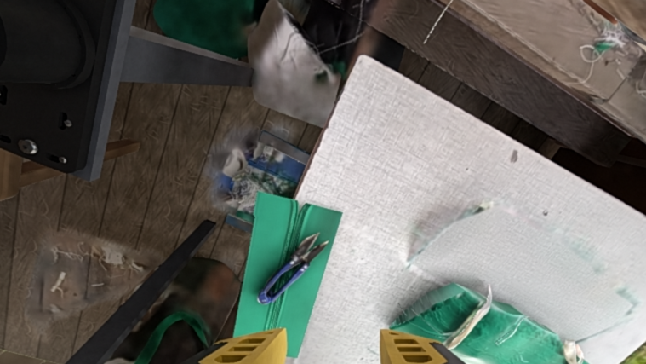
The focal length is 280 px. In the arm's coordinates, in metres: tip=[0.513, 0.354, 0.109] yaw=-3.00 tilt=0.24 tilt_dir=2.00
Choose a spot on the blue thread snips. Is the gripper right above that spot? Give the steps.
Blue thread snips: at (265, 292)
Where the gripper would land: (332, 221)
Gap right in the picture ~ -0.077 m
Gap up in the picture ~ -0.081 m
Picture right, in the arm's axes = (cos(yaw), sin(yaw)) = (cos(-3.00), sin(-3.00)) = (-0.990, -0.141)
Picture up, in the arm's axes = (-sin(yaw), cos(yaw)) = (0.141, -0.990)
Move = gap right * picture right + gap up * picture up = -0.077 * (-0.990, -0.141) + (-0.081) * (0.141, -0.990) = (0.065, 0.091) m
Goal = tip + move = (0.513, 0.354) + (0.065, 0.091) = (0.578, 0.445) m
Distance to move = sqrt(0.065**2 + 0.091**2) = 0.112 m
Lined up (within 0.02 m)? 0.112 >= 0.02, so no
